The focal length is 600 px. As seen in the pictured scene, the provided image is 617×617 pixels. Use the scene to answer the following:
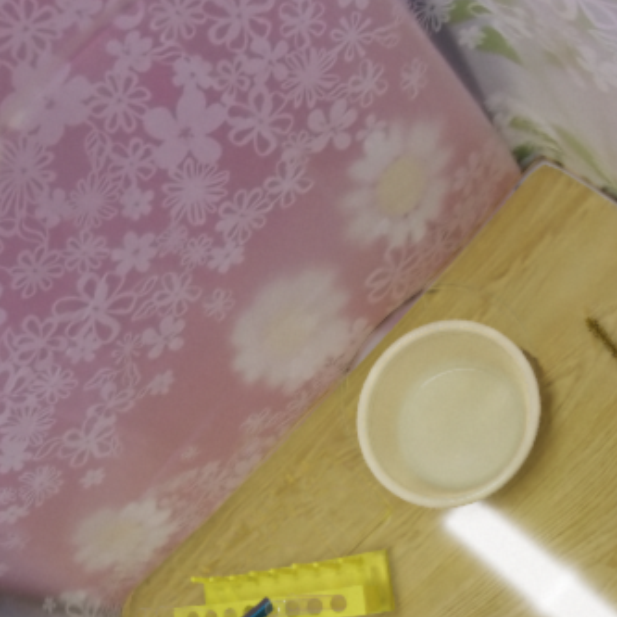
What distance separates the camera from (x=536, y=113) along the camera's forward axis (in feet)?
2.417

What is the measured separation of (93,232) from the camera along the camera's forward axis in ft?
1.688

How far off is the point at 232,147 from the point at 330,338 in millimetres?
333

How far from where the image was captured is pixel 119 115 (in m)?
0.473

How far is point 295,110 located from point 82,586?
74.2 cm

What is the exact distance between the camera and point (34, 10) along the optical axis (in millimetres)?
378

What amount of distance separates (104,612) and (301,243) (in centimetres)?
66.1

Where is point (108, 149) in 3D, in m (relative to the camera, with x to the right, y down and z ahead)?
(-0.168, -0.139, 0.483)

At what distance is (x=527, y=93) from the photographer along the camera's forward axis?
69.3cm

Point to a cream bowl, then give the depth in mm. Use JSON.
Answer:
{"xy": [462, 386], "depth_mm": 767}

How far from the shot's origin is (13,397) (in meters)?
0.542

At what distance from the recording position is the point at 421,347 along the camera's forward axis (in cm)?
76.1

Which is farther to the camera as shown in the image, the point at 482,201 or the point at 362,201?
the point at 482,201

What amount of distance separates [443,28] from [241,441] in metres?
0.596

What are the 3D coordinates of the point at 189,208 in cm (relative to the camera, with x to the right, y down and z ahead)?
(-11.3, -9.8, 56.9)

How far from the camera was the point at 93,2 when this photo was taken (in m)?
0.400
